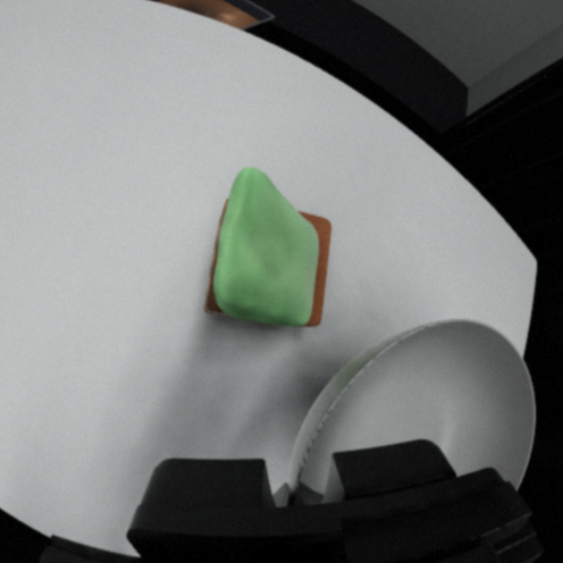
Straight-line distance, the surface at <59, 153> to the green block at <270, 258>? Use a full sentence.
The estimated distance from the green block at <270, 258> to the surface at <59, 153> is 23.8 cm.
distance camera the surface at <484, 378>
Use a full sentence.
From the lens, the surface at <484, 378> is about 17.3 cm away.
Depth-wise, the surface at <335, 49> or the green block at <270, 258>: which comes first? Use a full sentence.
Checking the surface at <335, 49> against the green block at <270, 258>, the one with less depth is the green block at <270, 258>.
I need to know: is the surface at <162, 209> nearer the camera than the surface at <455, 234> is?
yes
